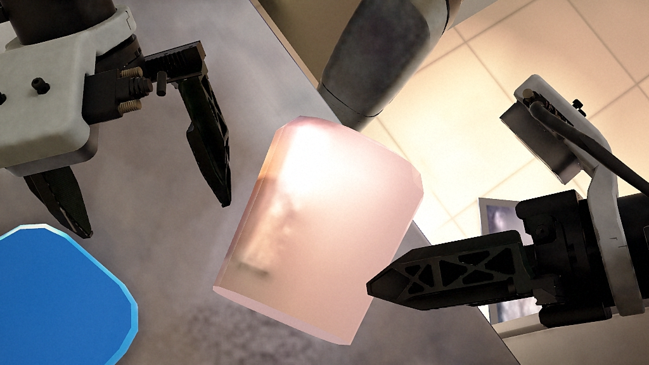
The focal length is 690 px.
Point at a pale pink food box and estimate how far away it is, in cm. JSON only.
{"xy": [297, 223], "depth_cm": 40.9}
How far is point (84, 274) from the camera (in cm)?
45.3
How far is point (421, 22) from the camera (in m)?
0.725
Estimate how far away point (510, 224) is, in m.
1.429
